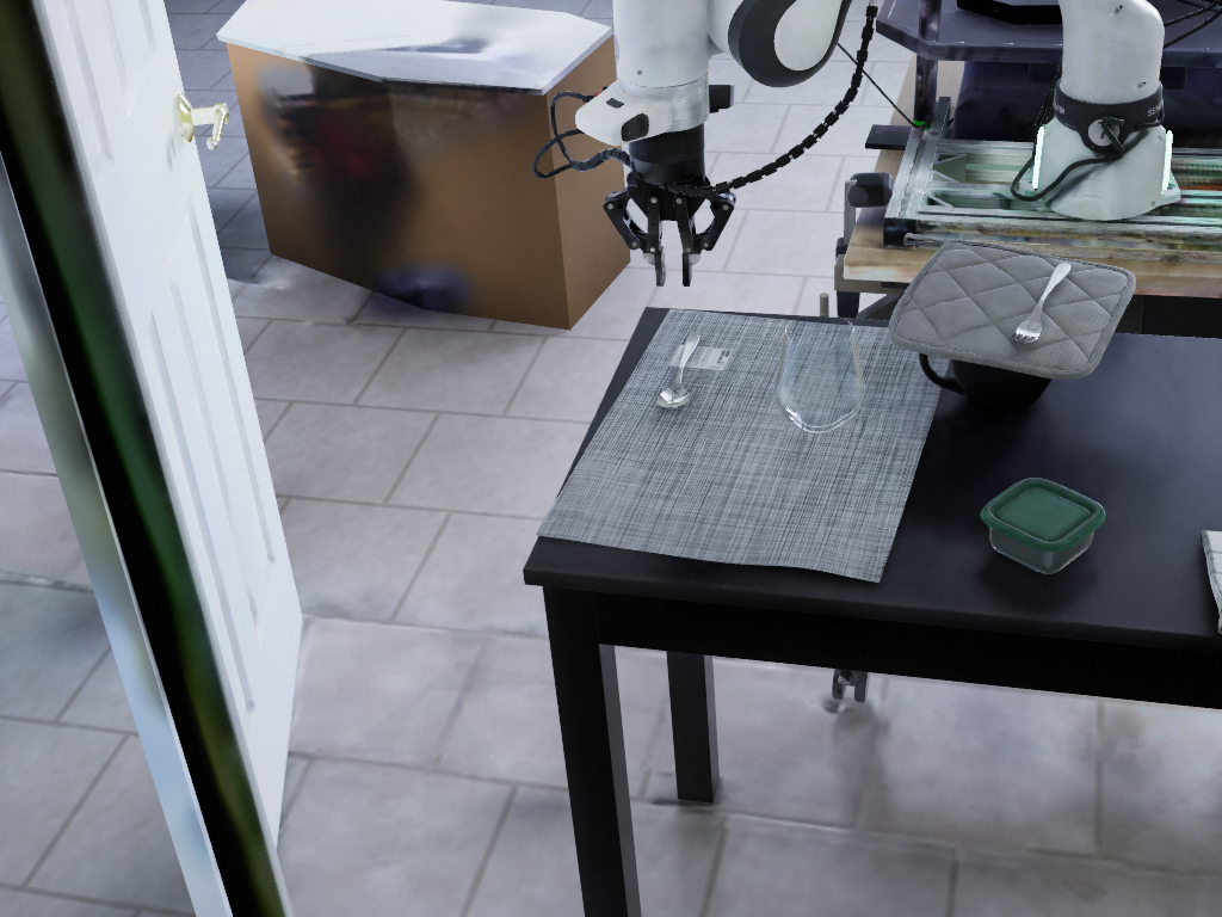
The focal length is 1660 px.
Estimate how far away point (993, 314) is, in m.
1.627
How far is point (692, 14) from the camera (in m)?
1.551
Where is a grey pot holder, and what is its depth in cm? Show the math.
Pixel: (989, 300)
Endpoints: (907, 289), (1115, 328)
Apparent size = √((1115 − 907)² + (328 − 289)²) = 212 px
Actual size ≈ 20.8 cm
Depth = focal length × actual size / apparent size = 1660 × 20.8 / 212 = 162.9 cm
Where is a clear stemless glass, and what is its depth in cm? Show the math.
Pixel: (810, 345)
Endpoints: (819, 314), (819, 433)
Apparent size = 433 − 314 = 119 px
Actual size ≈ 12.0 cm
Depth = focal length × actual size / apparent size = 1660 × 12.0 / 119 = 167.4 cm
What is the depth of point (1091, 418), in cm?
167.5
